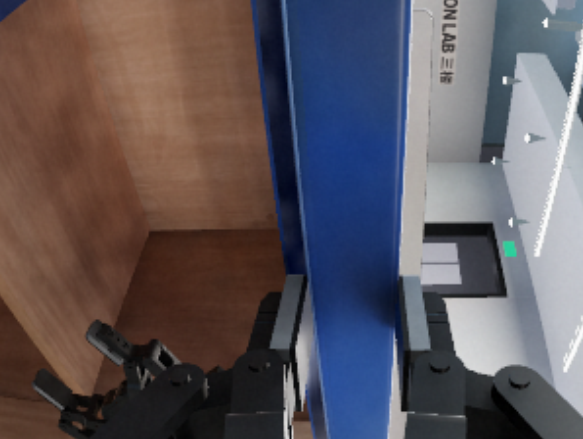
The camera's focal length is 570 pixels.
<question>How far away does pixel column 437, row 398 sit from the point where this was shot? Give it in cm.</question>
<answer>about 11.5 centimeters</answer>
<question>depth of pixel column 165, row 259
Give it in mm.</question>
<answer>about 1028 millimeters</answer>
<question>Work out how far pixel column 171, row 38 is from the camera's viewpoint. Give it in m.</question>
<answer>about 0.812 meters</answer>
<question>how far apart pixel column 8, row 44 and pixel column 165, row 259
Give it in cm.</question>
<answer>about 51.0 centimeters</answer>
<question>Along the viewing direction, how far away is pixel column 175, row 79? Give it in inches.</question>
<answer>about 33.9 inches</answer>
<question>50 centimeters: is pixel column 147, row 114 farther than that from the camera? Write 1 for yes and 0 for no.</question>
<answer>1</answer>
